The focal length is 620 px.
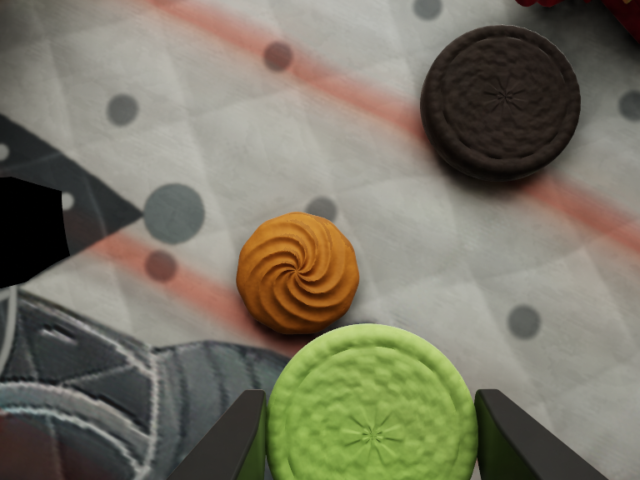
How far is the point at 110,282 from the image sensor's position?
171 millimetres

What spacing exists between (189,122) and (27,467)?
103 millimetres

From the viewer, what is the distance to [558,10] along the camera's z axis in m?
0.180

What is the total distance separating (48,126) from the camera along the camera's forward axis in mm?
176

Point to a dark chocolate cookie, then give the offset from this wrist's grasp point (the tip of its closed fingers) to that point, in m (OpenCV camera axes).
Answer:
(515, 107), offset (0.045, -0.070, 0.044)

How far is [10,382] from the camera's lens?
167 millimetres

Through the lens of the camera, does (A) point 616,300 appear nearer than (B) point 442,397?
No

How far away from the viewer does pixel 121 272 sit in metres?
0.171

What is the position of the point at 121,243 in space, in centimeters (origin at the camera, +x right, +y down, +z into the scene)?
(-5.5, 0.1, 17.2)

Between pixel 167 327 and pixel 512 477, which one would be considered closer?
pixel 512 477

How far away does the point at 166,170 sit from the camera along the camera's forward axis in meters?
0.174

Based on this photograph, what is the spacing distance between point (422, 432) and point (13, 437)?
0.114 m

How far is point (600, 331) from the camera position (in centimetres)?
17.0

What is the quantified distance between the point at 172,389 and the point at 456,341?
7.8cm

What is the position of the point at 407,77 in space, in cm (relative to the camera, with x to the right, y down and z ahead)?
(2.5, -4.7, 17.8)

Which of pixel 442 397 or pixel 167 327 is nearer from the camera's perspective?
pixel 442 397

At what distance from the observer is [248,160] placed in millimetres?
175

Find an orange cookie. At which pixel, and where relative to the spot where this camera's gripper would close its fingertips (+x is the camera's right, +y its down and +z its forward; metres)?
(295,269), offset (-0.014, -0.026, 0.037)

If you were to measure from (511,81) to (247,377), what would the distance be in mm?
107
